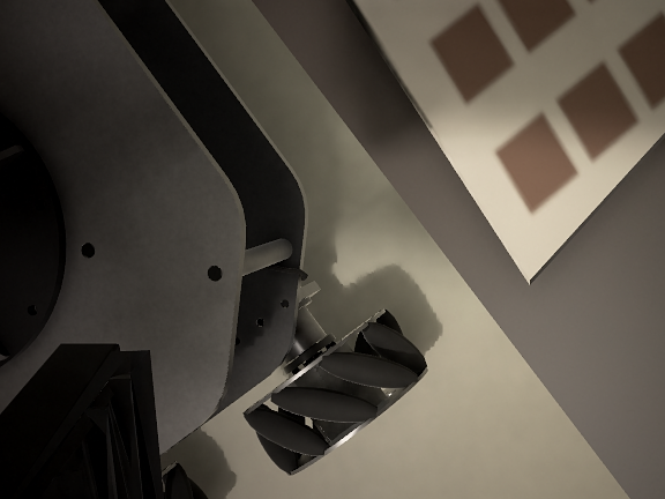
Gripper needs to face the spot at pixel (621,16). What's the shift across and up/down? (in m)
0.035 m to the right, 0.035 m up

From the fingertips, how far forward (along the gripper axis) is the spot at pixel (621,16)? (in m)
0.110 m

